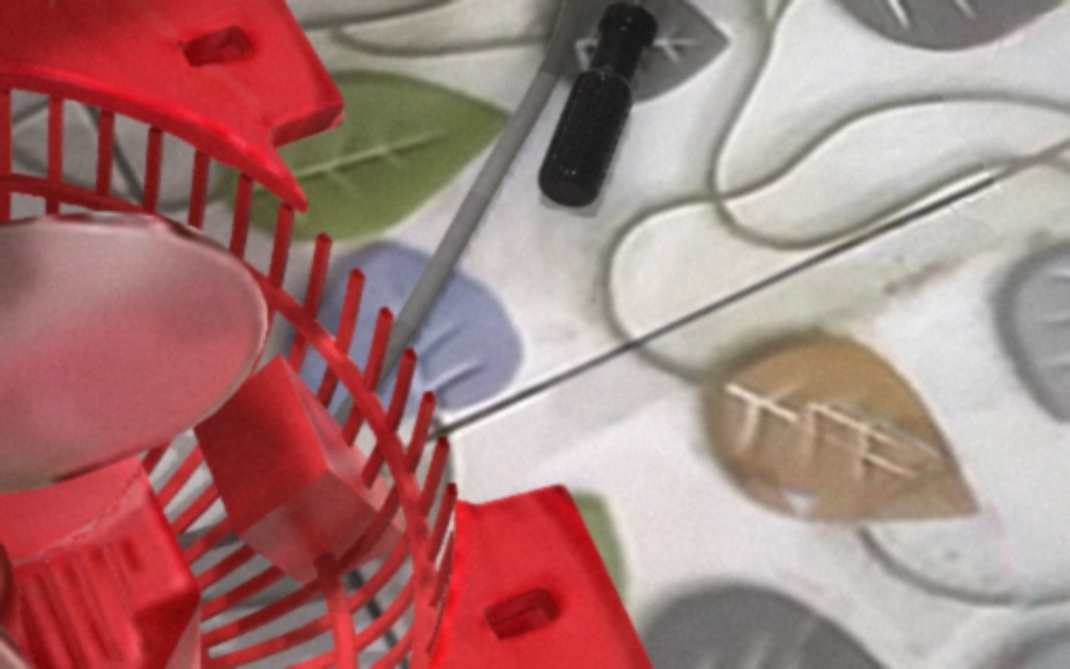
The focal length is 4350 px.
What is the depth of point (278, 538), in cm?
86.1
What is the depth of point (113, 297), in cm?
85.1
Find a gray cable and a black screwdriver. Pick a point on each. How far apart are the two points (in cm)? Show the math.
Gray cable: at (429, 283), depth ≈ 93.3 cm
Black screwdriver: at (600, 90), depth ≈ 94.9 cm
Difference across the image ≈ 5.6 cm
Depth difference = 94.9 - 93.3 = 1.6 cm
Distance = √(difference across the image² + depth difference²) = √(5.6² + 1.6²) = 5.8 cm
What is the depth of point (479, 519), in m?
0.813
